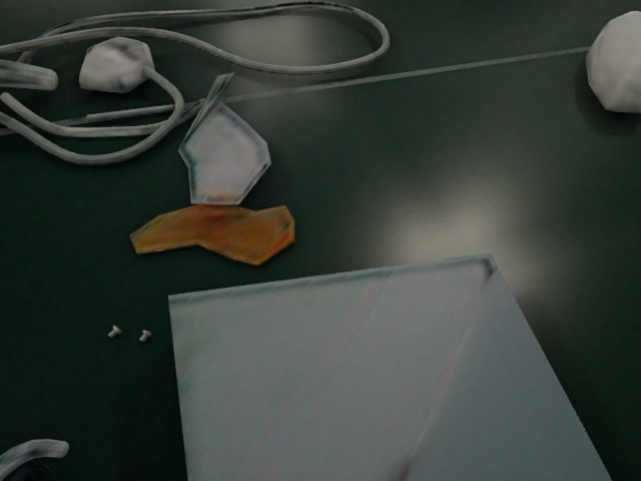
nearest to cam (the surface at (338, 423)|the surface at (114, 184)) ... the surface at (338, 423)
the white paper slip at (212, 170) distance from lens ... 29.2cm
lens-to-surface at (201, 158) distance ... 30.2cm
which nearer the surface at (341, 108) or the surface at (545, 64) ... the surface at (341, 108)
